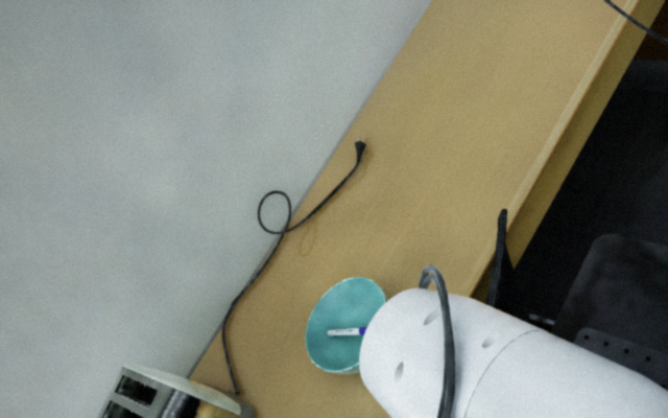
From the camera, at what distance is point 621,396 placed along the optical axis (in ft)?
1.06

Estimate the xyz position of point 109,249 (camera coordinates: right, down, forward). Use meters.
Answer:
(-0.448, 0.080, 1.194)

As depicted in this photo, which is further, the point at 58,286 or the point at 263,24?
the point at 263,24

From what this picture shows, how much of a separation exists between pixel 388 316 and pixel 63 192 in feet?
2.87

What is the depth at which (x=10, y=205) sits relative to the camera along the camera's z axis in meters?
1.07

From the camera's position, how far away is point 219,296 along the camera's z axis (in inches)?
54.01

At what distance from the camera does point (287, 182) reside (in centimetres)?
141.4

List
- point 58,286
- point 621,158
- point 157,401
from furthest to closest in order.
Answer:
point 621,158 > point 58,286 > point 157,401

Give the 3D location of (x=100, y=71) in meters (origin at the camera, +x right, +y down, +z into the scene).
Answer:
(-0.432, -0.254, 1.110)

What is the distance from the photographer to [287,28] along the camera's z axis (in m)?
1.32

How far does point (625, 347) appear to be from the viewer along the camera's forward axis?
73.1 centimetres

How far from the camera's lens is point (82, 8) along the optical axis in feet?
3.51

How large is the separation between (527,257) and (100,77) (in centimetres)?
135.9

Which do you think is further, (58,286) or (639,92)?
(639,92)

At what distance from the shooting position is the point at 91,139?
1.13 metres

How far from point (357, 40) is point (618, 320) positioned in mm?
924

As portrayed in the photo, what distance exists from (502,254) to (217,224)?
2.301 ft

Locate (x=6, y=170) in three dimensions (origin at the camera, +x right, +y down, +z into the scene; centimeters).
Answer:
(-57.5, -6.7, 105.3)

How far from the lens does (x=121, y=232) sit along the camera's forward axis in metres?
1.20

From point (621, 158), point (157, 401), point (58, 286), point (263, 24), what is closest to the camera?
point (157, 401)

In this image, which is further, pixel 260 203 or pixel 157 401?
pixel 260 203

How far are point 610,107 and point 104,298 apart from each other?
1.67 metres

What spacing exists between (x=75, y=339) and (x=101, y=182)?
319 mm
